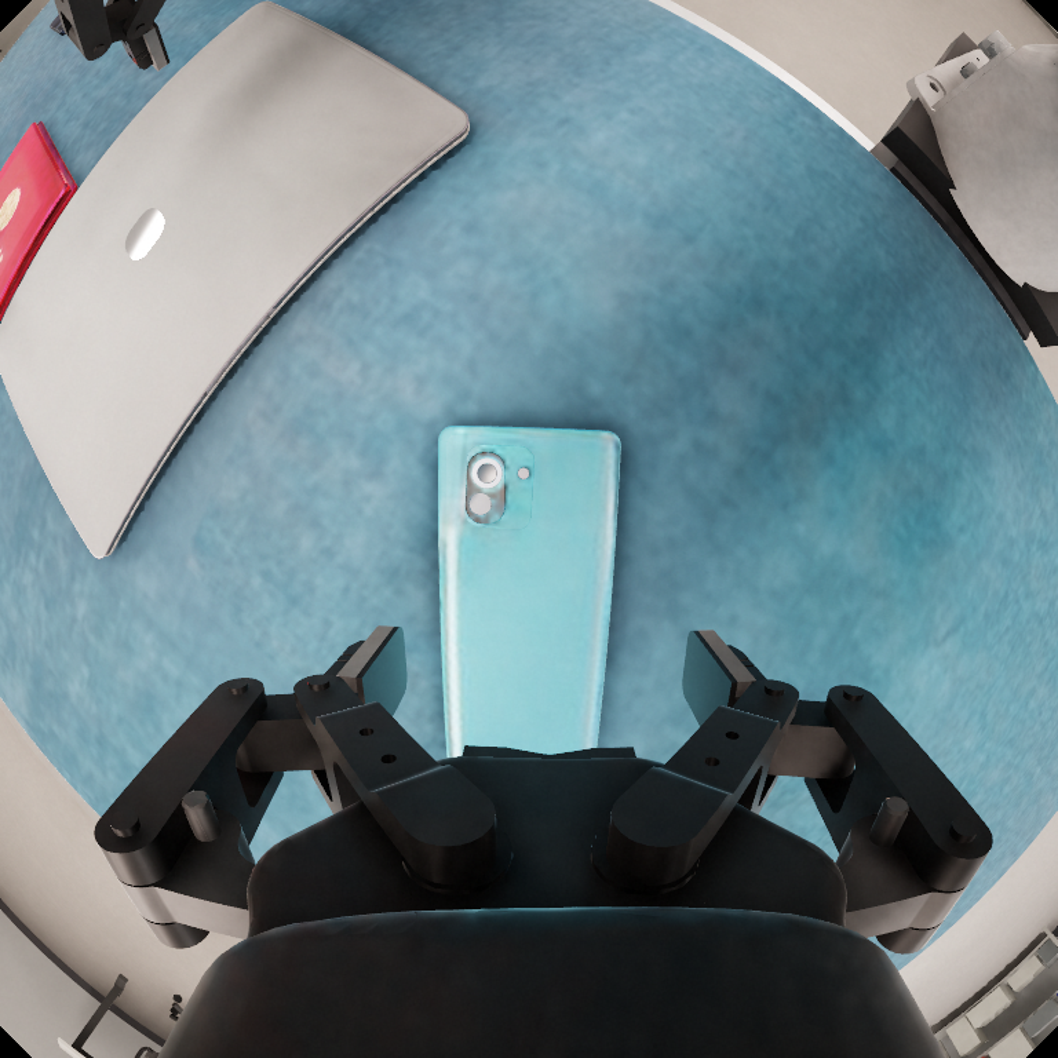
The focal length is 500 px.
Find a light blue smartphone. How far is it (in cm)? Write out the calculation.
Position in the image: (553, 599)
Endpoints: (439, 591), (611, 591)
Span in pixels = 611 - 439 = 172 px
Actual span ≈ 7.3 cm
Distance = focal length · actual span / span in pixels = 500 · 7.3 / 172 = 21.2 cm
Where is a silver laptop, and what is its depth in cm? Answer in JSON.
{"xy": [84, 391], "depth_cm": 19.4}
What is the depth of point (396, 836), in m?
0.055
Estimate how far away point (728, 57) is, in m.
0.171
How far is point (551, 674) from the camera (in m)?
0.216
